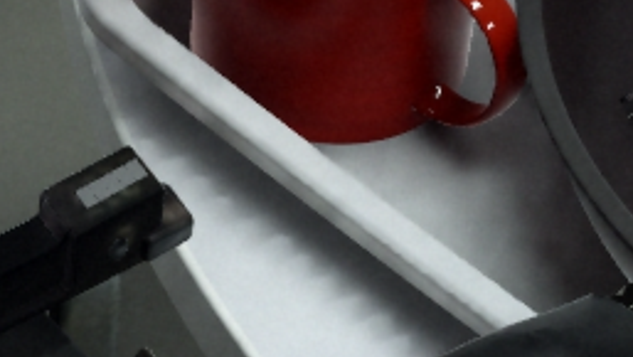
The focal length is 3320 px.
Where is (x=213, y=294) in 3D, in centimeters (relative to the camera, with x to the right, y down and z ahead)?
(-2.8, 3.1, 90.3)

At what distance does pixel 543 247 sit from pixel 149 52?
0.122m

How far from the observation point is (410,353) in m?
0.895

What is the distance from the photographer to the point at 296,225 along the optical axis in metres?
0.924

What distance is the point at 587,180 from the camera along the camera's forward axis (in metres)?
0.857

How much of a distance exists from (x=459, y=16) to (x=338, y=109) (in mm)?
43

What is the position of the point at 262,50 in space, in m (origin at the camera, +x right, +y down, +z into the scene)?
(-0.015, -0.036, 0.920)

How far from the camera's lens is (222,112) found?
35.84 inches

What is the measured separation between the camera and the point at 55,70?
6.569ft

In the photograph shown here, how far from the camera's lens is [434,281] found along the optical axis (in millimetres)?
875

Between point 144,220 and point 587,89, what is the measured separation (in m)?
0.189

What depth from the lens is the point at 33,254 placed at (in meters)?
0.785

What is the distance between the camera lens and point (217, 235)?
919 mm

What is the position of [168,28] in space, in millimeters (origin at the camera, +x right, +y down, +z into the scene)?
(-43, -44, 967)

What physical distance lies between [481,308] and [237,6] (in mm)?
115

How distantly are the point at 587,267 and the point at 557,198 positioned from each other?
27 millimetres

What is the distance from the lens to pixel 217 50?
3.068 ft

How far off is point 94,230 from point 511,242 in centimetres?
16.9
